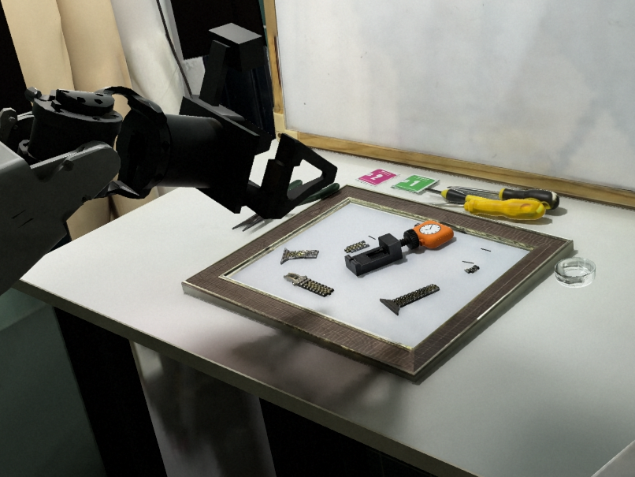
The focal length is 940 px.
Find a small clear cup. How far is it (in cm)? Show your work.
Position in the image: (583, 268)
Edges: (554, 272), (595, 272)
Apparent size = 595 - 554 = 41 px
Physical size ~ 3.7 cm
Distance = focal length * physical size / apparent size = 940 * 3.7 / 41 = 84.8 cm
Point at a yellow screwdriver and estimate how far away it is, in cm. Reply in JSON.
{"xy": [530, 214], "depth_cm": 99.3}
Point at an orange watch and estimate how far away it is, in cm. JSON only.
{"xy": [438, 236], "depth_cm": 96.3}
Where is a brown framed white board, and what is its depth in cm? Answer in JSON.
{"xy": [518, 259], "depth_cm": 92.3}
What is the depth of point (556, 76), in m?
1.009
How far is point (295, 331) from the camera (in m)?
0.855
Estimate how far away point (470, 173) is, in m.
1.120
